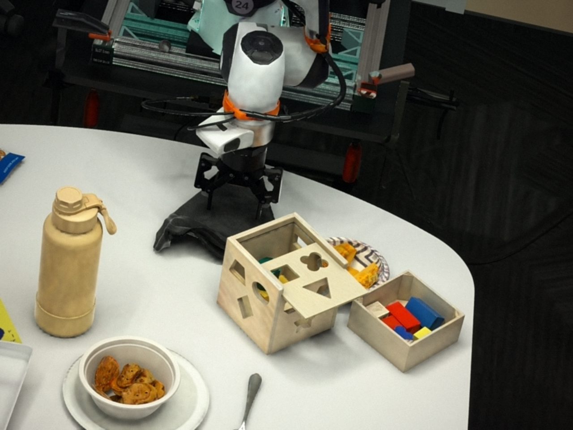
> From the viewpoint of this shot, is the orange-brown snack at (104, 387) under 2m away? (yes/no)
no
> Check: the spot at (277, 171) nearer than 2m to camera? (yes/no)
no
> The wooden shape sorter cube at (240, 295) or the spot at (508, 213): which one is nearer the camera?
the wooden shape sorter cube at (240, 295)
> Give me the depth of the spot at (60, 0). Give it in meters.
3.67m
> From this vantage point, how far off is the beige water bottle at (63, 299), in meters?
3.00m
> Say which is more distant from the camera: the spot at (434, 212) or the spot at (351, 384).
the spot at (434, 212)
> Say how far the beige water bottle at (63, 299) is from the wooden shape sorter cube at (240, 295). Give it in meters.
0.29m
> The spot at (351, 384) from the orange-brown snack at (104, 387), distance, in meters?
0.39m
